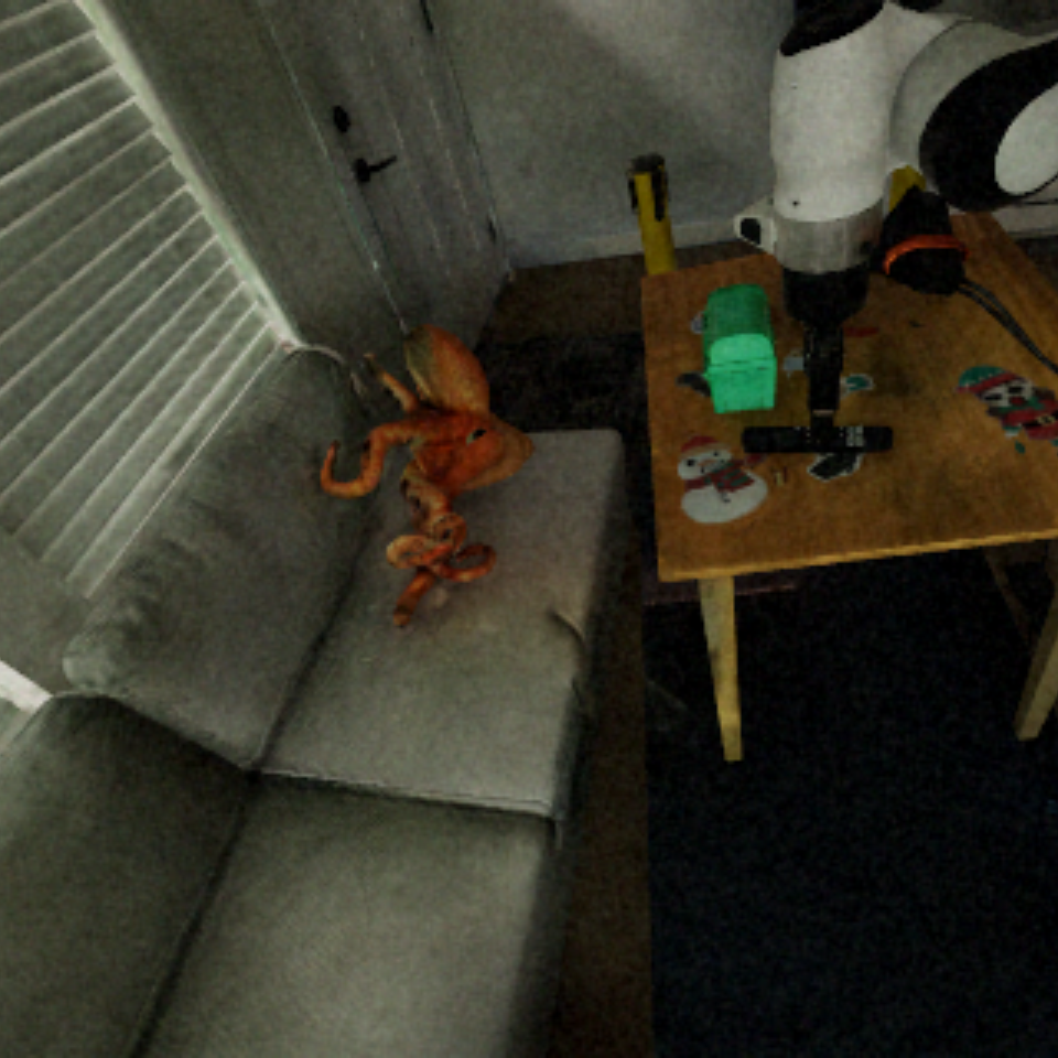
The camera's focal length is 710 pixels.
Q1. will need to grip the green treasure chest, how wide is it
Answer in mm.
A1. The green treasure chest: about 75 millimetres.

Q2. So how long's the green treasure chest? Answer in mm.
A2. Approximately 151 millimetres.

Q3. Give me the depth of the black remote control located at (881, 438). Answer in mm.
A3. Depth: 757 millimetres.

